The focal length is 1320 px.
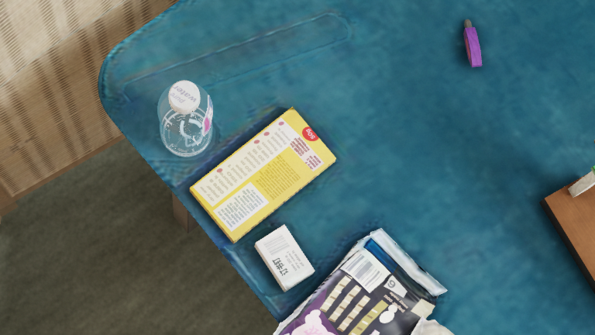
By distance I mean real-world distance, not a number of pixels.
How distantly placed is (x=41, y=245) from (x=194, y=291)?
0.27 metres

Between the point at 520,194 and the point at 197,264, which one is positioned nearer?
the point at 520,194

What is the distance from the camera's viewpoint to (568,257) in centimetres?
152.8

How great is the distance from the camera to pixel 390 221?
1.52m

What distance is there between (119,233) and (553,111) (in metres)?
0.92

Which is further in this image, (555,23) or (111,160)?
(111,160)

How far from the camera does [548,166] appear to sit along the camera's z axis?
1.55 metres

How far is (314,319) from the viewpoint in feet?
4.82

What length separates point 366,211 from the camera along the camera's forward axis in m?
1.52

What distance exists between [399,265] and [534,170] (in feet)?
0.66

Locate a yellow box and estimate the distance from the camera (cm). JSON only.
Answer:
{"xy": [253, 179], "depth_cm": 150.3}

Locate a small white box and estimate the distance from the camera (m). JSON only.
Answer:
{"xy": [289, 267], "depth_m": 1.476}

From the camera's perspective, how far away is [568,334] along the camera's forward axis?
1.51m

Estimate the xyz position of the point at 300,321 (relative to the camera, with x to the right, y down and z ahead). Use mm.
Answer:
(4, 171, 1468)

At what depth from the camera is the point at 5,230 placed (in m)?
2.23

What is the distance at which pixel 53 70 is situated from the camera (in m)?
1.70

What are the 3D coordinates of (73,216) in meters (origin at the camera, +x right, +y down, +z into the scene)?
(-0.379, 0.083, 2.241)

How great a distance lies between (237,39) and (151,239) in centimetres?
76.0
